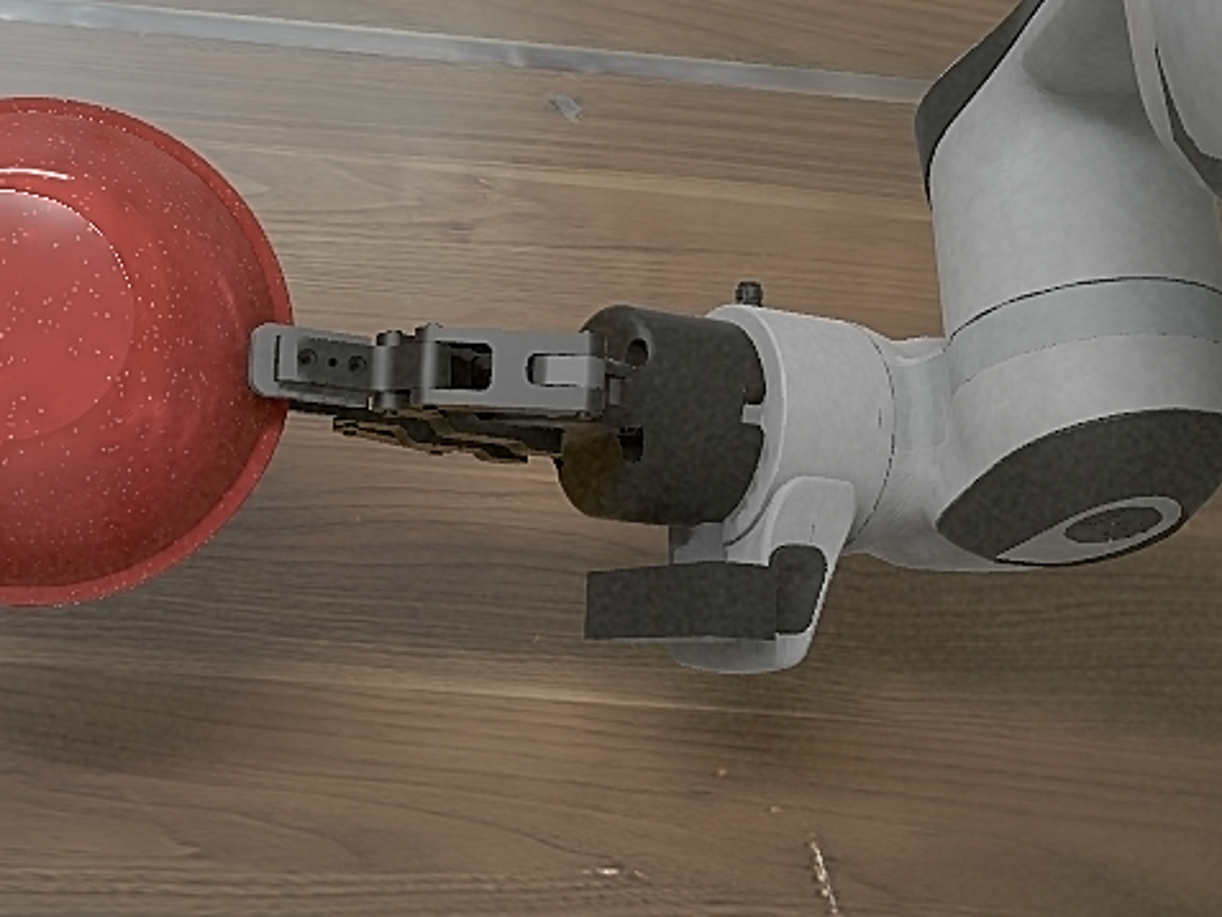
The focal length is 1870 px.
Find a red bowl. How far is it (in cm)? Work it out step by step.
Position in the image: (57, 303)
Endpoints: (13, 606), (43, 97)
Apparent size = √((43 − 13)² + (606 − 97)²) = 510 px
Actual size ≈ 16.0 cm
Depth = focal length × actual size / apparent size = 1870 × 16.0 / 510 = 58.7 cm
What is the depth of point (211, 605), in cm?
76.7
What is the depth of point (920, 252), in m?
0.923
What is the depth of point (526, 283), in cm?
87.8
